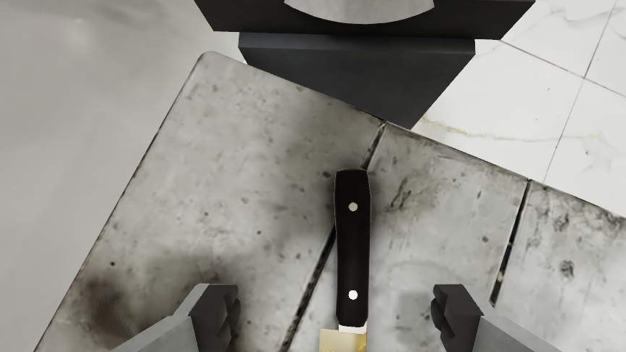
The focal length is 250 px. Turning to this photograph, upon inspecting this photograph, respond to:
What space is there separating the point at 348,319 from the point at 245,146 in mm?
101

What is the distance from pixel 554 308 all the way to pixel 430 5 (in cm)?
16.4

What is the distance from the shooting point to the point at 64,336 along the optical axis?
0.13 meters

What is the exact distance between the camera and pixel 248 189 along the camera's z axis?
13.5 centimetres

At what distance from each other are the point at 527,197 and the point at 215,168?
0.17 metres

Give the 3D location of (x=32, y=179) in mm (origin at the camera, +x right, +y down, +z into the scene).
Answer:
(-286, 5, 288)

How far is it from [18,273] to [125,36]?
0.30m

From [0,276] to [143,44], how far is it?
0.30 metres

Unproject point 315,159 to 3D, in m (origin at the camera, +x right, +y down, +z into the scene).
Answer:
(0.003, -0.009, 0.134)

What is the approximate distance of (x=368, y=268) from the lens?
0.367 feet

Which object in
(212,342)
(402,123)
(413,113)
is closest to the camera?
(212,342)

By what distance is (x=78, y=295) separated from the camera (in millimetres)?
133

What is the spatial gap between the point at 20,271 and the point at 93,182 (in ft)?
0.41

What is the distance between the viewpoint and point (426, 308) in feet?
0.38

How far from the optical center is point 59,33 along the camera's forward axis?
250mm

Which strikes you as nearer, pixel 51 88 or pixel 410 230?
pixel 410 230

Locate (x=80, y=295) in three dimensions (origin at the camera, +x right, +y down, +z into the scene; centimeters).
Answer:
(-11.3, 6.0, 13.3)

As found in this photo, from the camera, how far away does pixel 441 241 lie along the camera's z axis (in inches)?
4.73

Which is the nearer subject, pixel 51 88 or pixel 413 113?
pixel 413 113

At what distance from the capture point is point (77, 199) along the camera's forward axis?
34.1 centimetres

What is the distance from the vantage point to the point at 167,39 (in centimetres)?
34.1

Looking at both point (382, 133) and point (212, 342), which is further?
point (382, 133)

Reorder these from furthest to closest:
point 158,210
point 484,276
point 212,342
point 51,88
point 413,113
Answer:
point 51,88 → point 413,113 → point 158,210 → point 484,276 → point 212,342
